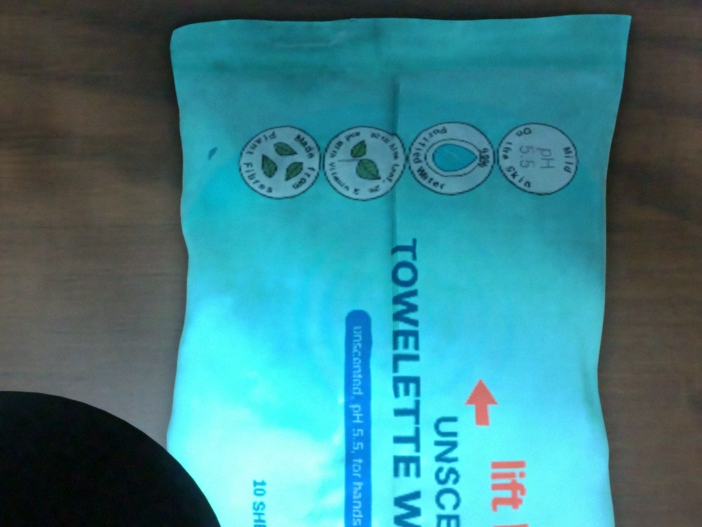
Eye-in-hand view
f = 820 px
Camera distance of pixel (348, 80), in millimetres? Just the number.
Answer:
156
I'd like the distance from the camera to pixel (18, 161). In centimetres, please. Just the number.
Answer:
17.1
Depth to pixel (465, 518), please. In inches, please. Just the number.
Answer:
5.1
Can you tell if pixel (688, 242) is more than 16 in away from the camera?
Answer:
nope
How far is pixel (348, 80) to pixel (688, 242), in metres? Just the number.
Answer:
0.077
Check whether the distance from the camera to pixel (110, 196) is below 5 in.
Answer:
nope
